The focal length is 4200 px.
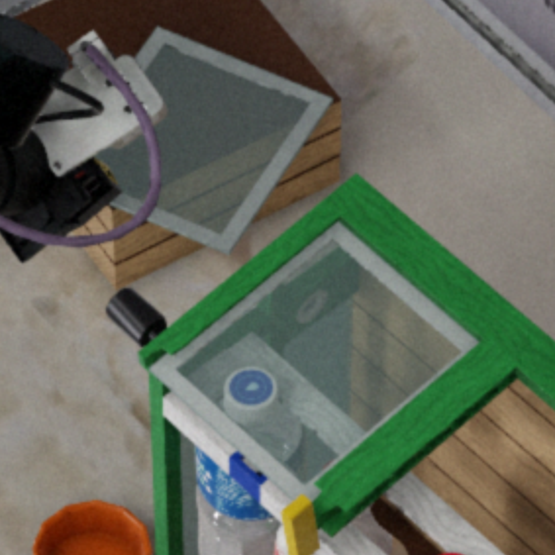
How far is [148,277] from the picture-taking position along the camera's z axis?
270.0cm

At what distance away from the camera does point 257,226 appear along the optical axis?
2725 mm

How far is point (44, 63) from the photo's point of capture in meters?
2.421

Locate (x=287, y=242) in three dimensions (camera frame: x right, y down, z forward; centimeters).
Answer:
(0.6, -2.0, 236.0)

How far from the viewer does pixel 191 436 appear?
2357 mm

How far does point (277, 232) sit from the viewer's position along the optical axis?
2722 mm

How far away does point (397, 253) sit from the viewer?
7.708 ft

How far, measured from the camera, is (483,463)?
2448 mm

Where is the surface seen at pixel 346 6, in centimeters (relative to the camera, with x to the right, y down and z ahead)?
(4.6, -18.3, 283.8)

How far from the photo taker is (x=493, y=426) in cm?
241.1

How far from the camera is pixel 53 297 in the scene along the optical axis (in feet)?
8.825
